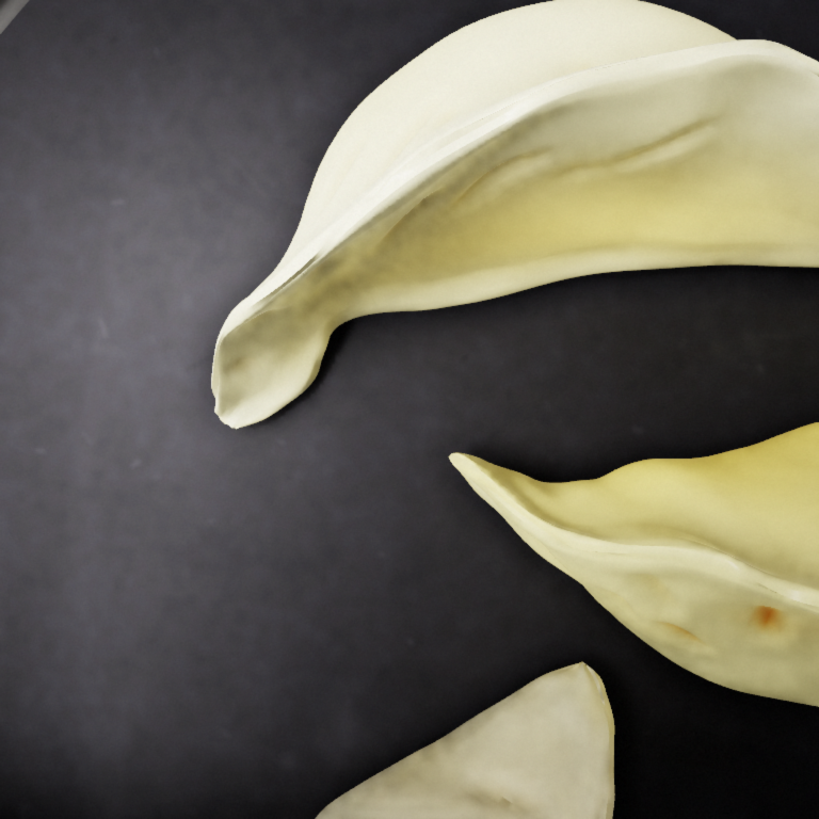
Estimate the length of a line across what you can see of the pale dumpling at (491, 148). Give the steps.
Real size ≈ 2.7 cm
Edge pixels: (459, 29), (530, 287)
Apparent size = √((530 − 459)² + (287 − 29)²) = 268 px
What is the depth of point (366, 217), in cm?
5.5
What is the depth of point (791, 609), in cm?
6.0
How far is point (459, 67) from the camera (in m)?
0.06
